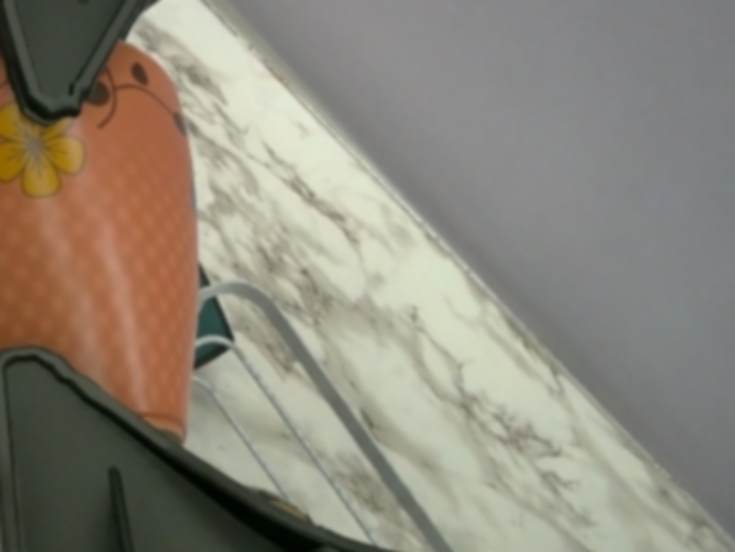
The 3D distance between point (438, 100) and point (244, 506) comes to 0.67 m.
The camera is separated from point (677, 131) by 0.78 m.
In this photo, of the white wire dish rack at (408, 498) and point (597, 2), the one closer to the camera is the white wire dish rack at (408, 498).
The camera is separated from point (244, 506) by 0.23 m.
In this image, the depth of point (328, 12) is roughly 0.88 m.
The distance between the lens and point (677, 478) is 0.88 m.
